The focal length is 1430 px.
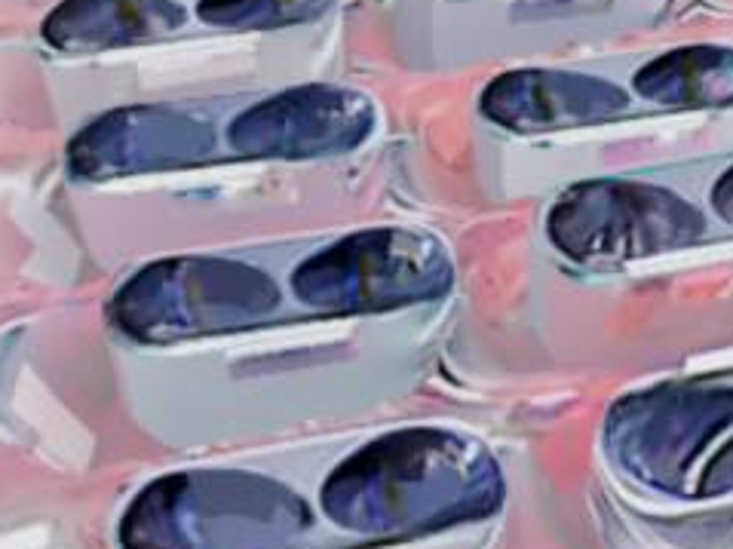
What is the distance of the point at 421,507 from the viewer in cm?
21.2

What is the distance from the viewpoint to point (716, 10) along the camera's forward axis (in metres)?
0.28

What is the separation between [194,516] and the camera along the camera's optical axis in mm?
208

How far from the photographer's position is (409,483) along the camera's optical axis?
0.21 meters

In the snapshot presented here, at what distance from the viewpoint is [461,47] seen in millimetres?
274

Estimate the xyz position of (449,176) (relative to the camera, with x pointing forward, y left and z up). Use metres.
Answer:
(0.271, -0.016, 0.019)

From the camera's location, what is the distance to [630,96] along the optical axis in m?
0.25

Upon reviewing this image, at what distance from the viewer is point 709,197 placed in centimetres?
22.4

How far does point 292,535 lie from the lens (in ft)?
0.67

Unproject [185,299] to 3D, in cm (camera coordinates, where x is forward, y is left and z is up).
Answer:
(23.4, 2.9, -0.4)

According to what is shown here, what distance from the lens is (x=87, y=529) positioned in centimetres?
21.3
